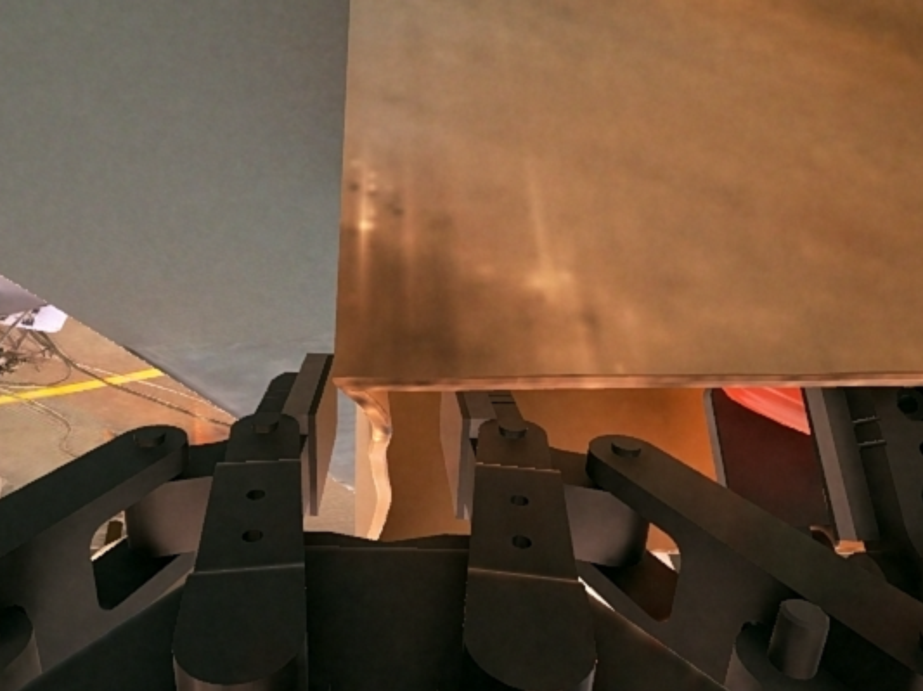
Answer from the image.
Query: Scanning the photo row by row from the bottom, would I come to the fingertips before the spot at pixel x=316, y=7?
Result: yes
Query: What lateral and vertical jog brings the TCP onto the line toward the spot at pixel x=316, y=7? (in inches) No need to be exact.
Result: left: 1; up: 4
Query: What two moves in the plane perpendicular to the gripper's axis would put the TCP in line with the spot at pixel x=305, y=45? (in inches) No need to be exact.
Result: left: 1; up: 3
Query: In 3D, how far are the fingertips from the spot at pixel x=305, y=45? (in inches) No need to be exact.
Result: 6
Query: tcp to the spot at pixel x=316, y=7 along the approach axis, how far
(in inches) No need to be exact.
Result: 4
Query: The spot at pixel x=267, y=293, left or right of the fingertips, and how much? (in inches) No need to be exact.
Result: left: 3
